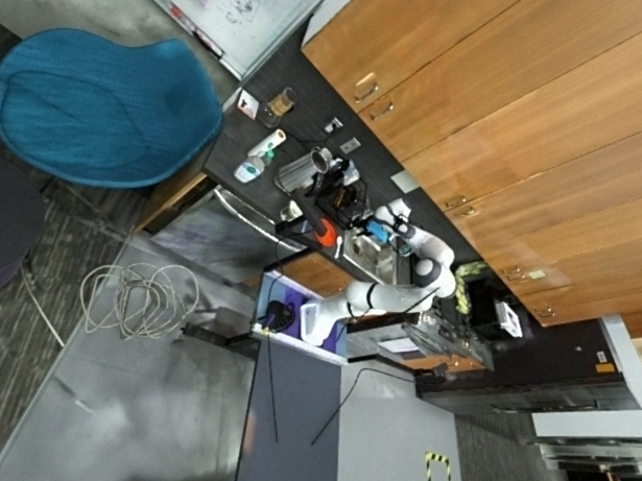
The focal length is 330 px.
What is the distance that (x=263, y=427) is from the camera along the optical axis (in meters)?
1.295

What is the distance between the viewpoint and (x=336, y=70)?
4.201 ft

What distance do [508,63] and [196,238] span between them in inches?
64.02

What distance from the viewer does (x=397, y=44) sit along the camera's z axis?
3.851 feet

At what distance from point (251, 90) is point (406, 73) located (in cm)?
84.9

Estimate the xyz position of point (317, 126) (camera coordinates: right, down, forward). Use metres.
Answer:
(-0.009, -0.641, 1.848)

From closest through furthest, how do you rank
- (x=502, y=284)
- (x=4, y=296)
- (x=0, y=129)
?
(x=0, y=129) < (x=4, y=296) < (x=502, y=284)

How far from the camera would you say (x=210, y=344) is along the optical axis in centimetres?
204.9

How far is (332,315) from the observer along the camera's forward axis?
60.05 inches

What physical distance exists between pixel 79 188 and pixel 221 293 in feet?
3.229

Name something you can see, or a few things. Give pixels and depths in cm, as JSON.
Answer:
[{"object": "lounge chair", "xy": [57, 86], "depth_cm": 151.8}, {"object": "cabinet door", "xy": [425, 0], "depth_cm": 105.5}, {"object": "curved silver bar", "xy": [215, 226], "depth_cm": 169.1}]

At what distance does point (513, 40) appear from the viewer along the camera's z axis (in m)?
1.112

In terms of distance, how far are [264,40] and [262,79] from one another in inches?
7.77

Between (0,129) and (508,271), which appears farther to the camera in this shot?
(508,271)

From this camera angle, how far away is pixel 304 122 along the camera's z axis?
183.7 cm

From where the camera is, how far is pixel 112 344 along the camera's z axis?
1686 millimetres

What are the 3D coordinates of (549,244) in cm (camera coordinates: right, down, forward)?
(142.0, 2.7, 197.1)

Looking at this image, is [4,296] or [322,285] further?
[322,285]
